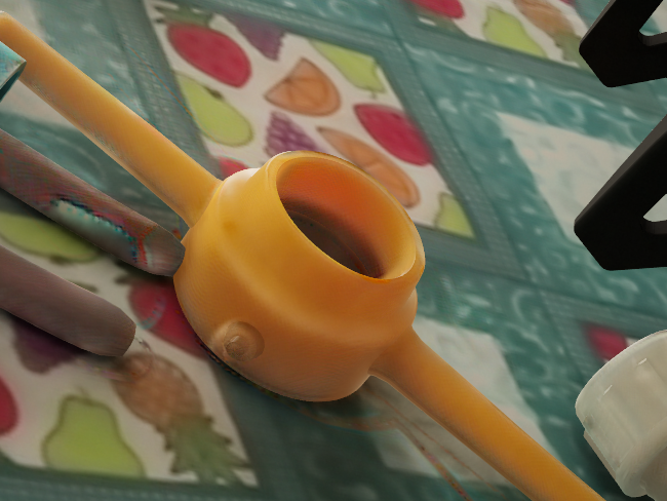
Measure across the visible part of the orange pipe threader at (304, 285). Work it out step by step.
Real size ~ 6.2 cm
Edge pixels: (213, 352), (406, 212)
Size in the image = sqrt((406 - 213)**2 + (352 - 212)**2) = 238 px
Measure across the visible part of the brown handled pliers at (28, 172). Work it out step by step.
Real size ~ 1.3 cm
Edge pixels: (15, 196), (39, 153)
Size in the image = sqrt((39 - 15)**2 + (196 - 153)**2) = 49 px
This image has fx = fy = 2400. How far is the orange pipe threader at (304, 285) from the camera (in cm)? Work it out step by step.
Distance = focal length * real size / size in the image = 2400 * 6.2 / 238 = 62.5 cm
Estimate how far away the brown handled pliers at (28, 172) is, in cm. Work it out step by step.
Distance = focal length * real size / size in the image = 2400 * 1.3 / 49 = 63.7 cm
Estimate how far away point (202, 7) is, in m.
0.702
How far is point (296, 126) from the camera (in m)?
0.681
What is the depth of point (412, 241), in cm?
59.7
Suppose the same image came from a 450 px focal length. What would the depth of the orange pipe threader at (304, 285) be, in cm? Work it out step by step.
Distance = focal length * real size / size in the image = 450 * 6.2 / 238 = 11.7 cm
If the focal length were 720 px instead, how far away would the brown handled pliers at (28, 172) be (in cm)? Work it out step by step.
Distance = focal length * real size / size in the image = 720 * 1.3 / 49 = 19.1 cm
